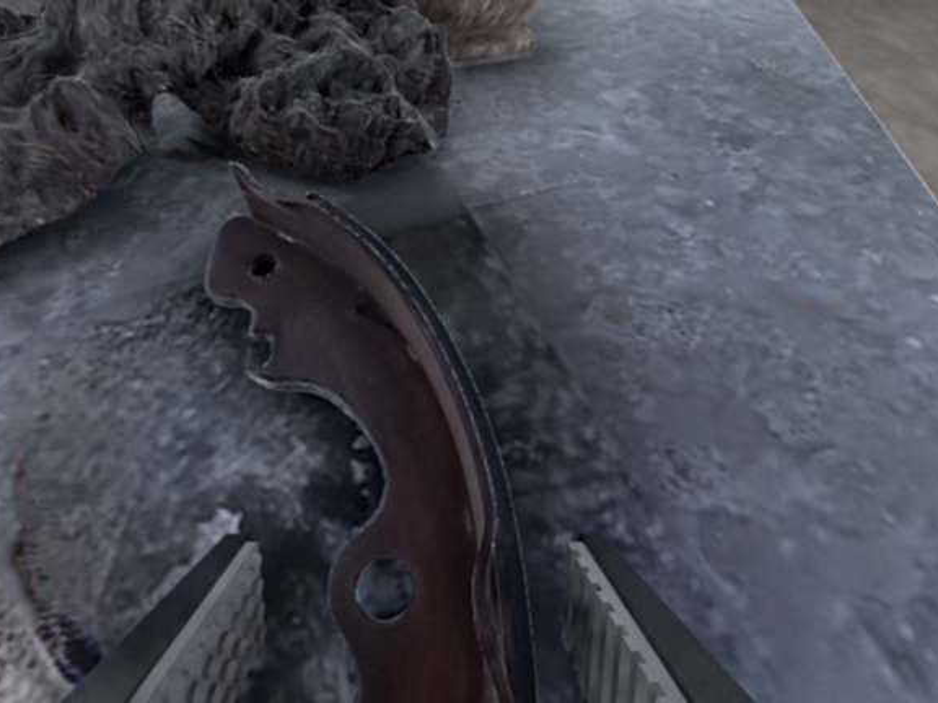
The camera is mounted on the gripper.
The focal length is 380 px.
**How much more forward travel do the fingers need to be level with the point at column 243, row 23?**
78 mm

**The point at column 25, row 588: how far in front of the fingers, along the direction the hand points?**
9 mm

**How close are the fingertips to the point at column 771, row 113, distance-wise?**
245 mm

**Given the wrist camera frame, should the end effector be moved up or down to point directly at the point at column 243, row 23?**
Up

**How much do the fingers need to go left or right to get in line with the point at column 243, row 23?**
Left: 63 mm

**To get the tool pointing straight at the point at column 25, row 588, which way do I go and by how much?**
Left: 93 mm, down: 10 mm

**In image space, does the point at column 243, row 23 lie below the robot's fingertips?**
No

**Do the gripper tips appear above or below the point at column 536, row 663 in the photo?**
Above

